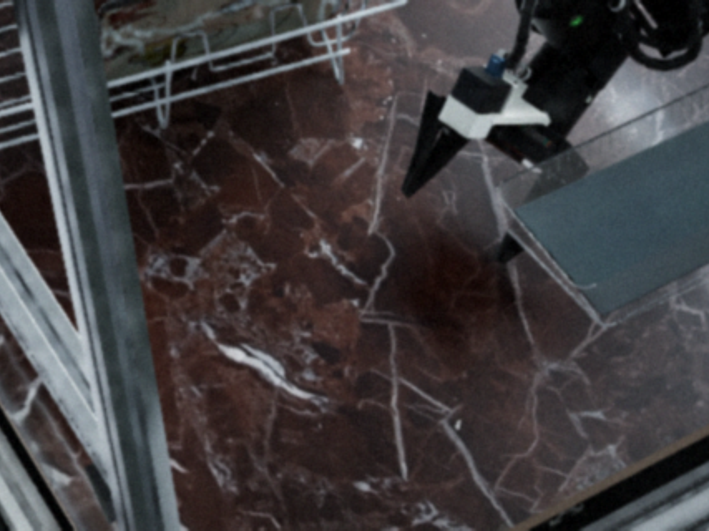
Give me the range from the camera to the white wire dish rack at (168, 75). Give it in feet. The white wire dish rack at (168, 75) sits about 7.7 ft away.
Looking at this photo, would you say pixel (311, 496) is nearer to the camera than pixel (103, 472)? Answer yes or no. no
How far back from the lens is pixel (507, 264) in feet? 7.7 ft from the camera.
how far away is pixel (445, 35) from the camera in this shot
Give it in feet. It's about 8.1 ft away.
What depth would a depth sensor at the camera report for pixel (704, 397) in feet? 7.4 ft, roughly.
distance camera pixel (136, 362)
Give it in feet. Depth: 5.4 ft.
